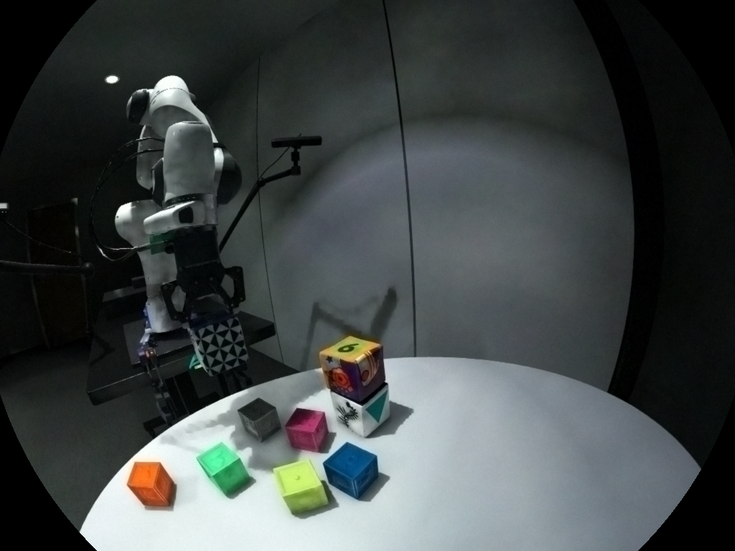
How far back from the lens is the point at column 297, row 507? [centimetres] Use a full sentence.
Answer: Judging by eye, the point at column 297, row 507 is 24.7 cm from the camera.
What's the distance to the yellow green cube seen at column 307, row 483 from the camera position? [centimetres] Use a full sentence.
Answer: The z-distance from the camera to the yellow green cube seen at column 307, row 483 is 26.0 cm.
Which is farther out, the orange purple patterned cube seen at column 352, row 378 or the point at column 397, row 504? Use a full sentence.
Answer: For the orange purple patterned cube seen at column 352, row 378 versus the point at column 397, row 504, the deeper object is the orange purple patterned cube seen at column 352, row 378.
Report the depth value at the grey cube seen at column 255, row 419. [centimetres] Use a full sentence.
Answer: Measured from the camera, the grey cube seen at column 255, row 419 is 38.7 cm away.
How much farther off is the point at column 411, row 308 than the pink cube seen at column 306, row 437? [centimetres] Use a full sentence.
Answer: The point at column 411, row 308 sits deeper in the scene than the pink cube seen at column 306, row 437, by 88.6 cm.
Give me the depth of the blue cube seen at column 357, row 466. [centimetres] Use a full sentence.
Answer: In this image, the depth of the blue cube seen at column 357, row 466 is roughly 29.0 cm.
